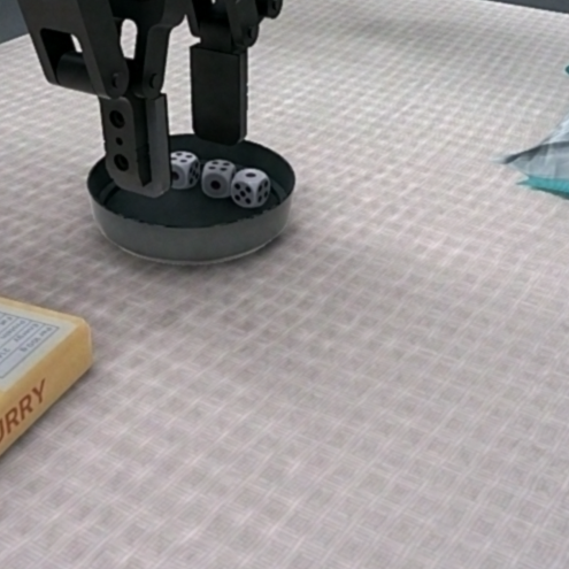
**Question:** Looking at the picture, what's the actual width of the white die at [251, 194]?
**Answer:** Roughly 1.6 cm.

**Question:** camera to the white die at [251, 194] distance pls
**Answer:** Roughly 36.7 cm.

